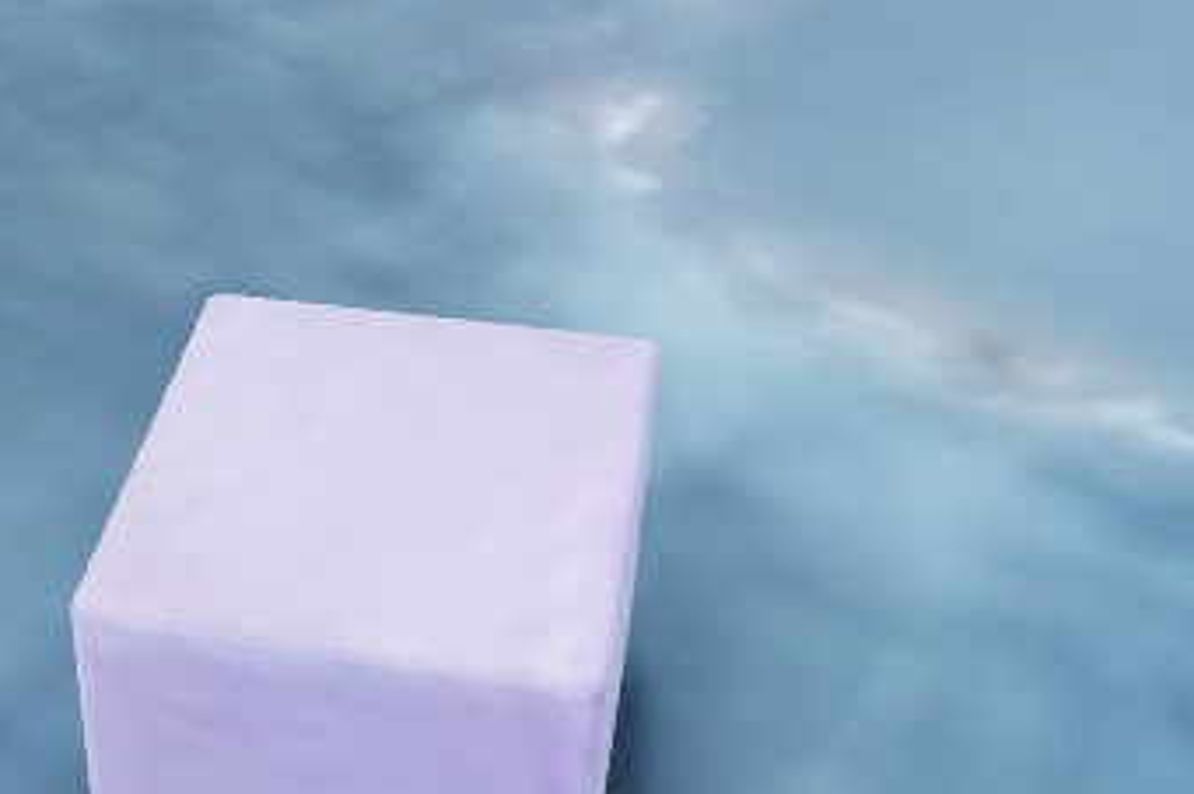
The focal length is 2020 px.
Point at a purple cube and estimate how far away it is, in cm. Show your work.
Position in the image: (250, 655)
Opposite edges: (80, 584), (622, 661)
Size in the image = sqrt((622 - 80)^2 + (661 - 584)^2) = 547 px
Physical size ≈ 3.7 cm
Distance = focal length * physical size / size in the image = 2020 * 3.7 / 547 = 13.7 cm
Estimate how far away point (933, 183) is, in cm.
24.7
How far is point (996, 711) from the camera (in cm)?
18.0
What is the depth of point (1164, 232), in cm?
24.4
